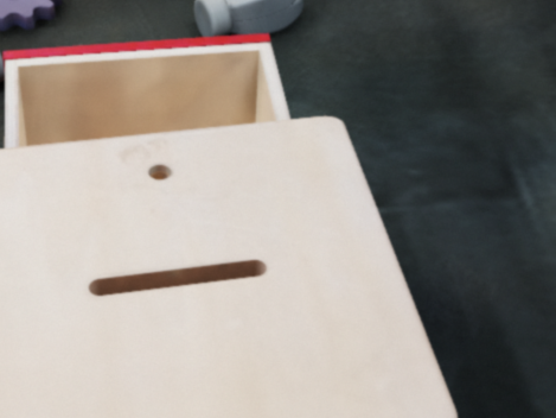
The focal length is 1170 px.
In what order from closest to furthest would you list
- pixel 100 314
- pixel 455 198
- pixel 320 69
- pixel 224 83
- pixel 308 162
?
pixel 100 314 → pixel 308 162 → pixel 224 83 → pixel 455 198 → pixel 320 69

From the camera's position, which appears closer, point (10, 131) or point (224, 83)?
point (10, 131)

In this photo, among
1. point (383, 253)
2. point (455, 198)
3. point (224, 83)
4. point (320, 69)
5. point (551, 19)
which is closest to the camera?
point (383, 253)

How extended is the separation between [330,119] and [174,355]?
0.424ft

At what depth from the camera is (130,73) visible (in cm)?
50.2

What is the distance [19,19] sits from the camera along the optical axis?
669mm

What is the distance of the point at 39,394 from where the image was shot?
1.147 ft

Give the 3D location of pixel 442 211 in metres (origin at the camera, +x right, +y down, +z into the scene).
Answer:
(0.081, 0.001, 0.576)

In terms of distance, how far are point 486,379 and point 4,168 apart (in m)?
0.222

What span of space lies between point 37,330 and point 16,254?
3.5 centimetres

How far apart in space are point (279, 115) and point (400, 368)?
14.3 centimetres

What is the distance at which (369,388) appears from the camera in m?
0.357

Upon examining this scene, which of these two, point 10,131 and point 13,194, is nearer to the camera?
point 13,194

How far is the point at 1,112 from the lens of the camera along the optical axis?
2.023ft

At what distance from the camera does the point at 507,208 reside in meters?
0.580

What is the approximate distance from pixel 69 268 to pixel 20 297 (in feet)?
0.064

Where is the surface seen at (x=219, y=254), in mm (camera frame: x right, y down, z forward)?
(-20, 15, 395)

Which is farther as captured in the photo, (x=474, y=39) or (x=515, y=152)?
(x=474, y=39)

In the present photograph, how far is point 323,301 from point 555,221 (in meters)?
0.228

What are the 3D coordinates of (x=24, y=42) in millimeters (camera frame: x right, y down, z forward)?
(-144, -95, 663)

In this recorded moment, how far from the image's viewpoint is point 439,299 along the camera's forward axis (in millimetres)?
534

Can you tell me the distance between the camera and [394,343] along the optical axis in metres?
0.371

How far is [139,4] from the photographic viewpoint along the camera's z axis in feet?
2.280
